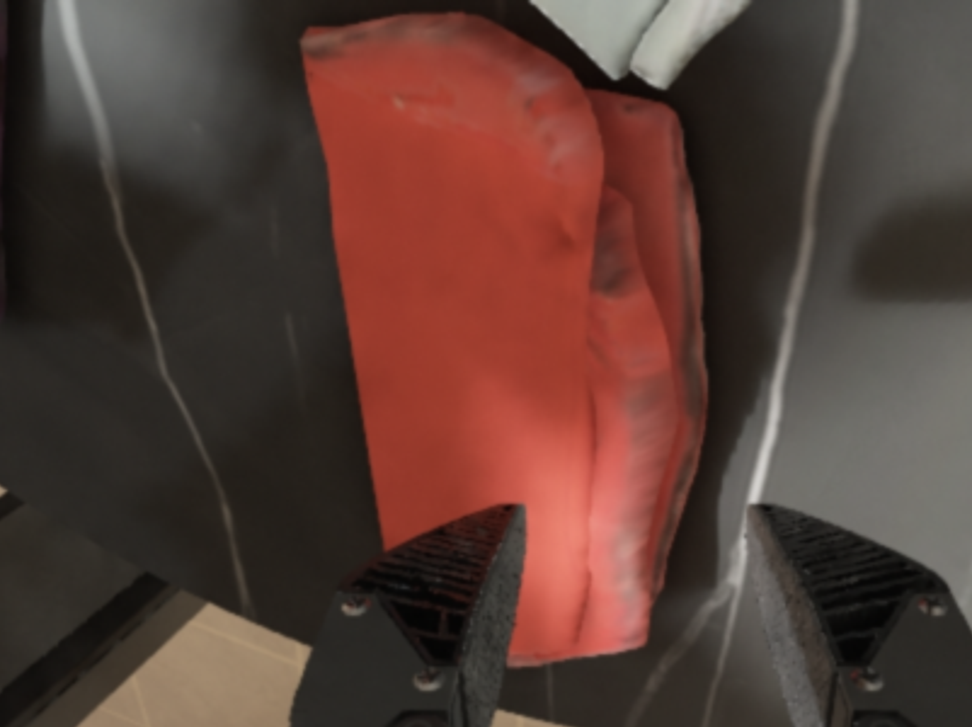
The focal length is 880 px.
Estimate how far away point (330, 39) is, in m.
0.259
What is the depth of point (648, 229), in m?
0.267
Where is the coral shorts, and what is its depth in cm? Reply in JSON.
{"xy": [464, 294], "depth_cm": 27.3}
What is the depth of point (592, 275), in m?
0.246
